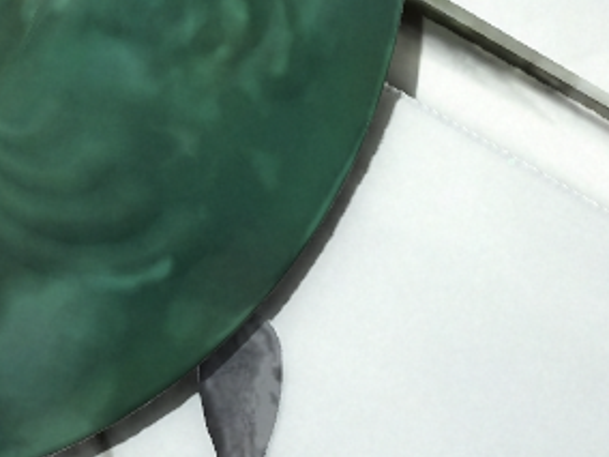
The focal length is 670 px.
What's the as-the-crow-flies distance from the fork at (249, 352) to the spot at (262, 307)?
0.010 m
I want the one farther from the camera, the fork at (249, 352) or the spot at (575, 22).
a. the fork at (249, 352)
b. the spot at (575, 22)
b
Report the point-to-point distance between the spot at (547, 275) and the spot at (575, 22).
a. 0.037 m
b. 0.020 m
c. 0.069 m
c
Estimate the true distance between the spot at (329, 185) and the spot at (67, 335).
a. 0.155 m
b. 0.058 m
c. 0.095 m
b
